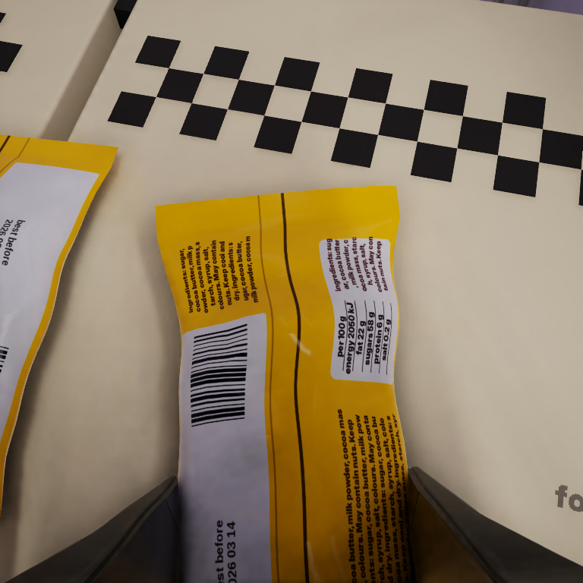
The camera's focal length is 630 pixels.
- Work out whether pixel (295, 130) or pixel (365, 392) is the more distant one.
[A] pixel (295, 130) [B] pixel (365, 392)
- [A]
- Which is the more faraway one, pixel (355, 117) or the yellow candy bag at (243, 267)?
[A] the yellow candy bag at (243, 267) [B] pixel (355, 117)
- [B]
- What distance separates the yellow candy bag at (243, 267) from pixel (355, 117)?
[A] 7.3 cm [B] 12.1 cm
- [A]
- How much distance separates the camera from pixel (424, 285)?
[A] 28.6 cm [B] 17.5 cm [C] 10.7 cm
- [B]
